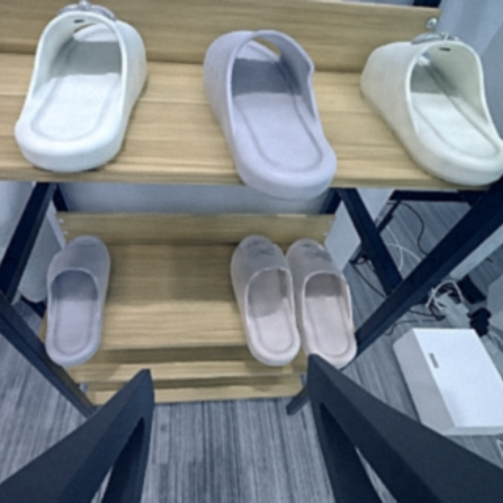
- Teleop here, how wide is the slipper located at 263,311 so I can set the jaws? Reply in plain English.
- roughly 0.106 metres
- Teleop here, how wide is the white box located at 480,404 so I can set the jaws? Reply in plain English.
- roughly 0.262 metres
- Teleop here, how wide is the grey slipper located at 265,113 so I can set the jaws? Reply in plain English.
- roughly 0.094 metres
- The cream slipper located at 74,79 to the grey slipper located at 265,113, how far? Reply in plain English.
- Looks like 0.201 metres.
